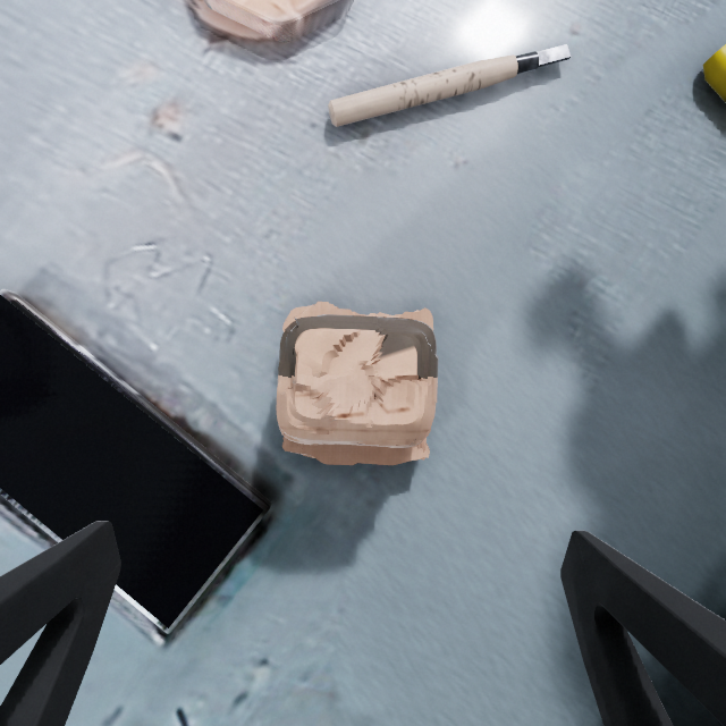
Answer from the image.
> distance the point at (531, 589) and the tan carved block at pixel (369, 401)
15.0 cm
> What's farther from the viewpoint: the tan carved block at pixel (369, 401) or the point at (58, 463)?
The point at (58, 463)
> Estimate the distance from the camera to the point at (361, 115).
24.3 cm
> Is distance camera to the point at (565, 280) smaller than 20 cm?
No
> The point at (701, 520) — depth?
24.1 cm
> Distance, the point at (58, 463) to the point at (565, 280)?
26.2 cm
